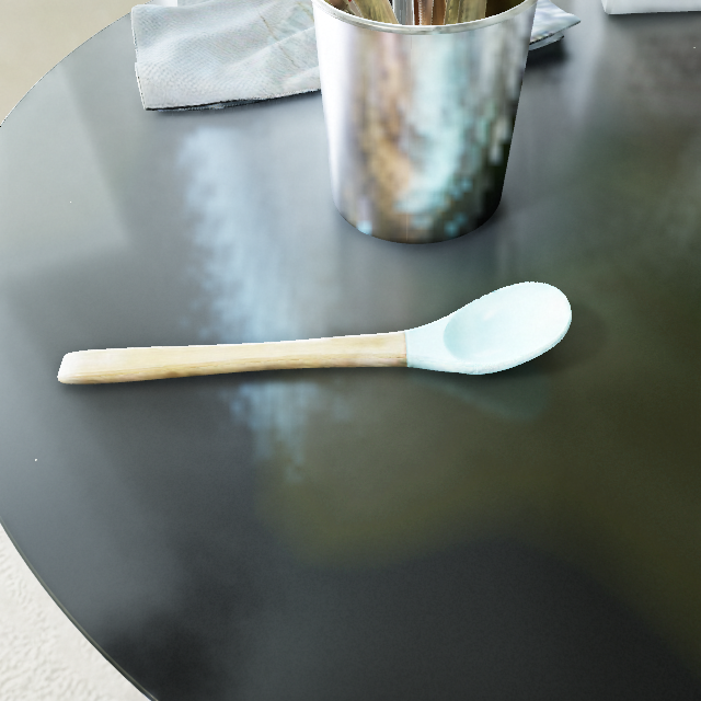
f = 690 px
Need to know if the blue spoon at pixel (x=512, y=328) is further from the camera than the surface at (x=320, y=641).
Yes
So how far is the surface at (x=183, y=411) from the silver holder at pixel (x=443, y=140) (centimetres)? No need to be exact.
23 cm
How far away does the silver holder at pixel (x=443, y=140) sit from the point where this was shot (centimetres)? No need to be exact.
43 cm
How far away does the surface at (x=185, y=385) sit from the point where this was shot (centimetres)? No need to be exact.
42 cm
